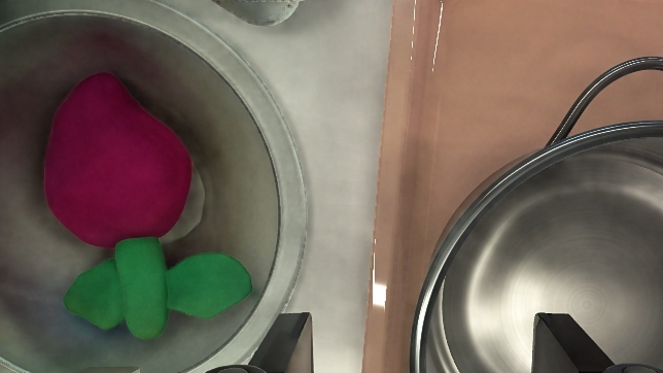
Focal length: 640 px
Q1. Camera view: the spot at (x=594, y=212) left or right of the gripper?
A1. right

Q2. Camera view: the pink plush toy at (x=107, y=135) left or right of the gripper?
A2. left

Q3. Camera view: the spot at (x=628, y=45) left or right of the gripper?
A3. right

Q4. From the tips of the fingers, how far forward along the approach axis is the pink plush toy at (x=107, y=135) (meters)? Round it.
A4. 0.12

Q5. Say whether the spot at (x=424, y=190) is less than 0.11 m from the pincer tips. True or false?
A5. True

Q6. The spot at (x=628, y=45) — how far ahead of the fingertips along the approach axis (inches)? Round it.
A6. 3

